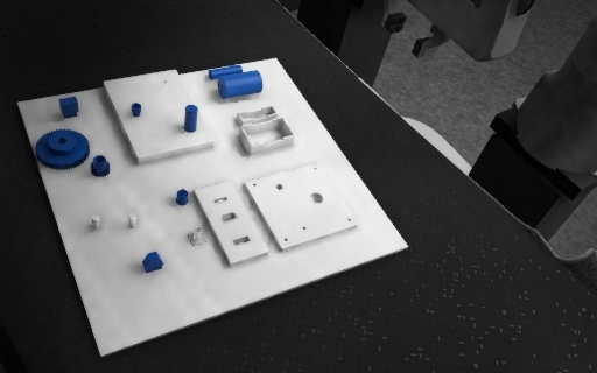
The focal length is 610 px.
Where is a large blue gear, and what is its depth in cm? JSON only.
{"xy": [65, 154], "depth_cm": 74.6}
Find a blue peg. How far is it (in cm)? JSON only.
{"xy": [191, 112], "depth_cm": 78.2}
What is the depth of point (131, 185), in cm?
74.9
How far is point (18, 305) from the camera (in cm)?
62.7
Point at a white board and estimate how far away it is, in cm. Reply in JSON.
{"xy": [259, 153], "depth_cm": 82.4}
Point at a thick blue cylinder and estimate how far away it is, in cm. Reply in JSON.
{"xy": [234, 83], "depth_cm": 86.3}
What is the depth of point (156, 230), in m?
0.714
